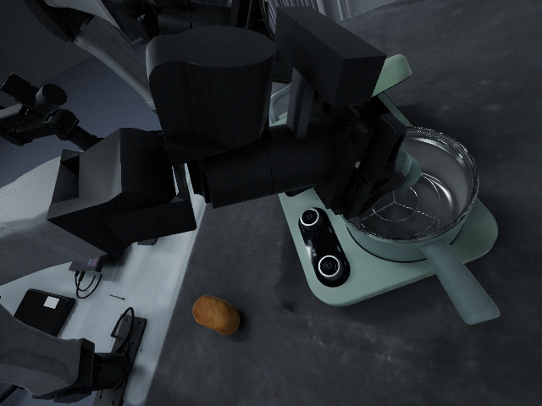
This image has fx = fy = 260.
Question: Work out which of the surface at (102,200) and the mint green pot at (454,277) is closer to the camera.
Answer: That's the surface at (102,200).

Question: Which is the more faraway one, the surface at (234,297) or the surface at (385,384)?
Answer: Probably the surface at (234,297).

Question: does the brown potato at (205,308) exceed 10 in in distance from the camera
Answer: yep

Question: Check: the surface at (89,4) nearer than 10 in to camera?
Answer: nope

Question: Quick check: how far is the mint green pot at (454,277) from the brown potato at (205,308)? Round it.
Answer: Around 15 in, point to point.

